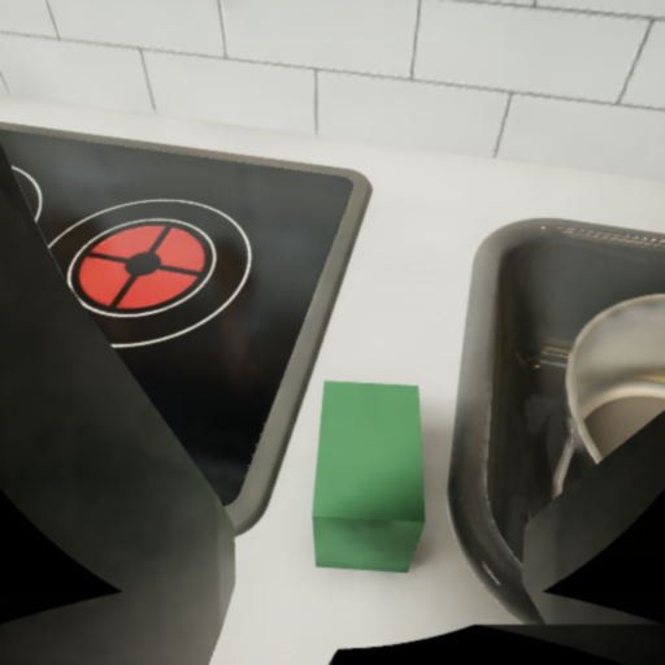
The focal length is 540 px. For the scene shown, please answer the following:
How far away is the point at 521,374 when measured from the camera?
10.51 inches

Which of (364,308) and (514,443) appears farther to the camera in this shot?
(514,443)

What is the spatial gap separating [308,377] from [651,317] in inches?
6.09

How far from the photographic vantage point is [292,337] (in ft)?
0.67

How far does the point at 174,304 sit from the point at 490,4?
19.0 centimetres

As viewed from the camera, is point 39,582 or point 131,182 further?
point 131,182

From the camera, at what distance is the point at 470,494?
0.529 ft

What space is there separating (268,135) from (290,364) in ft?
0.55

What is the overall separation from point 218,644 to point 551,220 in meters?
0.21

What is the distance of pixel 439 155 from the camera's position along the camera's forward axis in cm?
29.3

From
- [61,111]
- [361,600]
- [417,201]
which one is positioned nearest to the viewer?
[361,600]

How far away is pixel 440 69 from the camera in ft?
0.87

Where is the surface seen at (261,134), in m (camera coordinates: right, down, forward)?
(-0.040, -0.112, 0.307)

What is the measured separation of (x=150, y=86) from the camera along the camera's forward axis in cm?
30.9

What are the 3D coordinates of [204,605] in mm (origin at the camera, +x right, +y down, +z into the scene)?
(-18, 39, 78)

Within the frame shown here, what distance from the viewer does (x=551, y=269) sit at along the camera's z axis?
253 millimetres

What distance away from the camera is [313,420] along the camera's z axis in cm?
18.5

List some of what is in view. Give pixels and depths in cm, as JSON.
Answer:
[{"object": "green block", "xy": [361, 492], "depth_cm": 12.9}]
